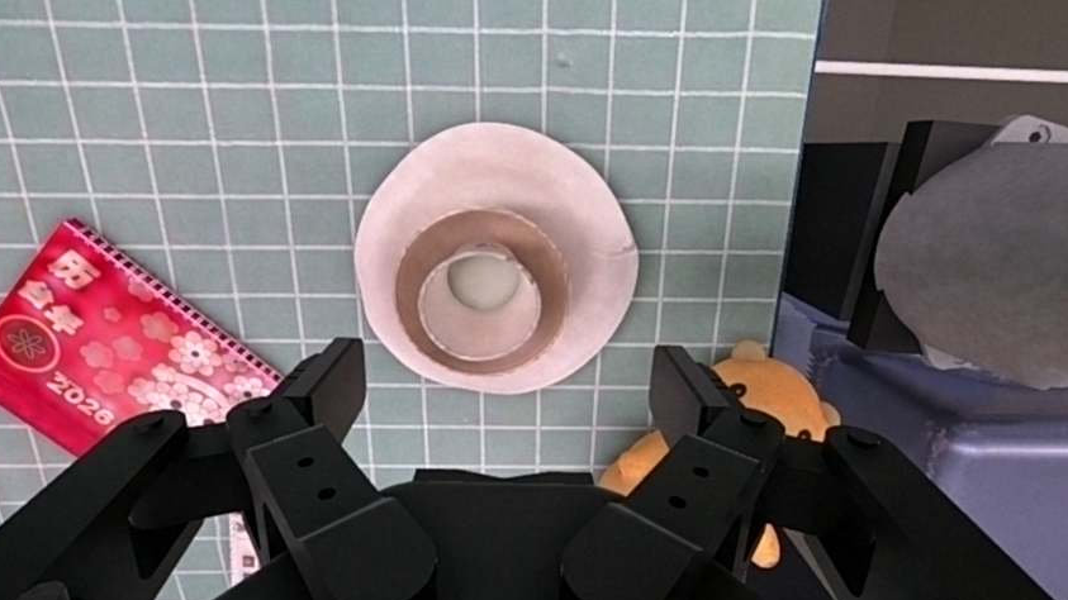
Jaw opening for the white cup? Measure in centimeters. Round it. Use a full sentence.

The true width of the white cup is 7cm.

